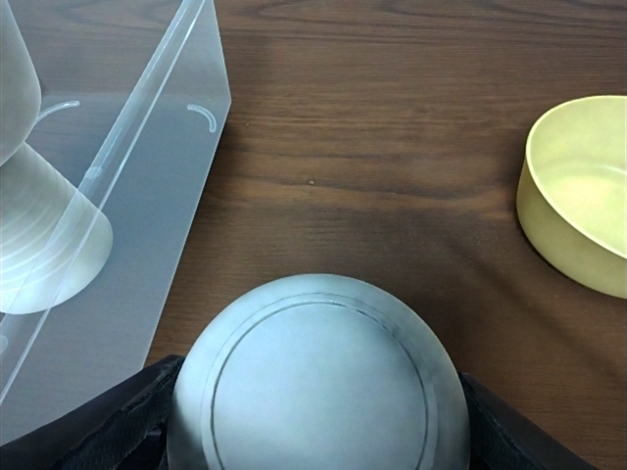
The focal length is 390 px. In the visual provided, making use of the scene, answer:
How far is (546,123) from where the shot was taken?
21.8 centimetres

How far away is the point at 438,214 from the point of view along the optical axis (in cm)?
23.9

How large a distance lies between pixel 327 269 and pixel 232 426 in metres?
0.15

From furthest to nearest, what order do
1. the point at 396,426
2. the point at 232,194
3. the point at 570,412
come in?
the point at 232,194
the point at 570,412
the point at 396,426

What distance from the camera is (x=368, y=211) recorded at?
0.24 metres

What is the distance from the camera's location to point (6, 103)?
0.13 metres

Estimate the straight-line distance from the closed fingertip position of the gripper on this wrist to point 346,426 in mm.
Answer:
26

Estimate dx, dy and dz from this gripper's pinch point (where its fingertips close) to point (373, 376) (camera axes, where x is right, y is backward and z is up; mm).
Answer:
(10, 20, 10)

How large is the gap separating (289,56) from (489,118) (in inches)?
6.91

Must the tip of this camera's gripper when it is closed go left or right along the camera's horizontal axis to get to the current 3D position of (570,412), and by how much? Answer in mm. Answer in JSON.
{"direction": "right", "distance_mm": 114}

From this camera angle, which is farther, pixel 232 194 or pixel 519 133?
pixel 519 133

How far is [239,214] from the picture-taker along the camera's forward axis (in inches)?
9.64

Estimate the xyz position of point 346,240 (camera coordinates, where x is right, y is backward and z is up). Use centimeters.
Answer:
(1.9, -23.1, -0.3)

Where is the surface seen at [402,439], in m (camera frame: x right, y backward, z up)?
(0.015, -0.067, -0.035)

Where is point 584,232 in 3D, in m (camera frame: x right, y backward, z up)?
(0.118, -0.170, 0.001)

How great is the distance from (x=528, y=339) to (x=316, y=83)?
9.41 inches

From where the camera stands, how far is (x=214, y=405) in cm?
7.0

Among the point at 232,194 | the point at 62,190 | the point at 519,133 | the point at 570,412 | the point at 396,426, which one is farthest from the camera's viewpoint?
the point at 519,133

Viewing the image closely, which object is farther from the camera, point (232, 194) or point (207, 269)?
point (232, 194)

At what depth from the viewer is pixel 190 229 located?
0.24 metres

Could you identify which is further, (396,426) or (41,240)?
(41,240)

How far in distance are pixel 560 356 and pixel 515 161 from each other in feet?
0.43

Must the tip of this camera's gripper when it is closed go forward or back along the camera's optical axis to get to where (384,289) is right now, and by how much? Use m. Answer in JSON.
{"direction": "forward", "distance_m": 0.119}

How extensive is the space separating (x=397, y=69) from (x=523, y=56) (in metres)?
0.11

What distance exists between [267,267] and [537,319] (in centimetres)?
14.4

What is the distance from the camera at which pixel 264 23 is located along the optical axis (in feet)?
1.23

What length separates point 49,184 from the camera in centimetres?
18.8
